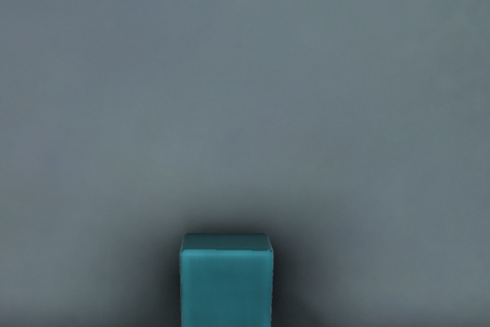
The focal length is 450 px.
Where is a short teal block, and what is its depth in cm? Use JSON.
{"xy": [220, 295], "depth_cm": 13.0}
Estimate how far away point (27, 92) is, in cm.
12.9
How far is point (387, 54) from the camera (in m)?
0.126
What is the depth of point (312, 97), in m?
0.130
